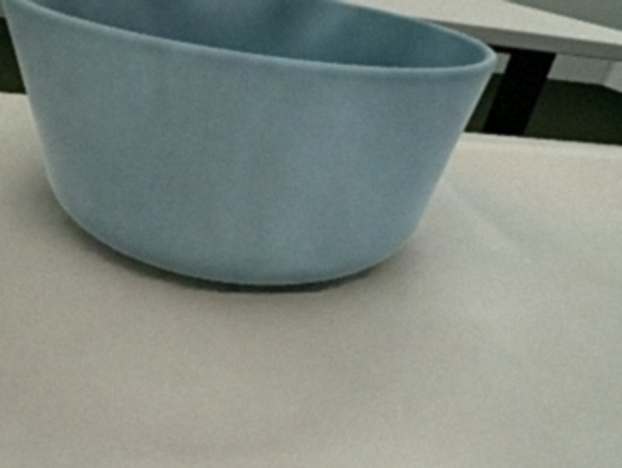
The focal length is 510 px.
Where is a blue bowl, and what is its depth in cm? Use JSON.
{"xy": [191, 136], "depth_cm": 8.5}
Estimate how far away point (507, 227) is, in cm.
15.6
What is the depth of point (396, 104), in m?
0.086
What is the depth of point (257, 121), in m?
0.083
